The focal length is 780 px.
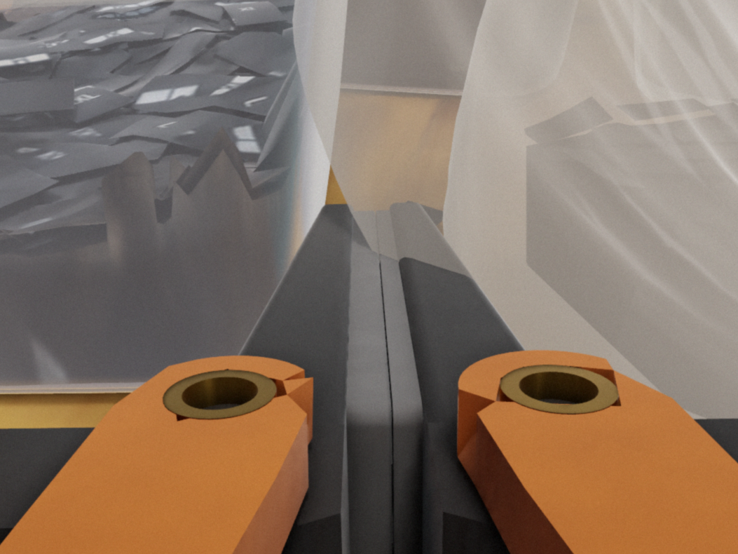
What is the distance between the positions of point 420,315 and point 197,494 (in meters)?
0.036

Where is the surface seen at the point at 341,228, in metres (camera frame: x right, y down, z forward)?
(-0.003, -0.006, 0.096)

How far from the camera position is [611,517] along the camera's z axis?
0.030 m

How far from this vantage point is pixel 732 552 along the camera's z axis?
2.8 centimetres

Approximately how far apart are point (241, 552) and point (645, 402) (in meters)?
0.022

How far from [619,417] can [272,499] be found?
1.7 cm

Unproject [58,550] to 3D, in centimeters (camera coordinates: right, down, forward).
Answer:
(-1.1, 1.0, 2.8)

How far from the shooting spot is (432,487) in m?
0.044

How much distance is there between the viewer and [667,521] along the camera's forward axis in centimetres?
3.0

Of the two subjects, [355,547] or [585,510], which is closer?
[585,510]

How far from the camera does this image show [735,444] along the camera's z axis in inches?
1.75

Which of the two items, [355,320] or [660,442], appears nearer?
[660,442]

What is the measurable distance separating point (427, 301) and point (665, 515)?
4.0cm

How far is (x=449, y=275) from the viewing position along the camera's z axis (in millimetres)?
77

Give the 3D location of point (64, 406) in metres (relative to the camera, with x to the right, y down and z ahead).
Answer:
(-0.051, 0.022, 0.130)

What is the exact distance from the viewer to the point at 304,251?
0.283 feet

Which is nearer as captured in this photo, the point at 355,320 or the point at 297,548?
the point at 297,548

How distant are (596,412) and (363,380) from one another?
0.067 feet

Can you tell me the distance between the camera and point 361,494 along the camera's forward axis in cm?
5.3

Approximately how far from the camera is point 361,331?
0.213ft
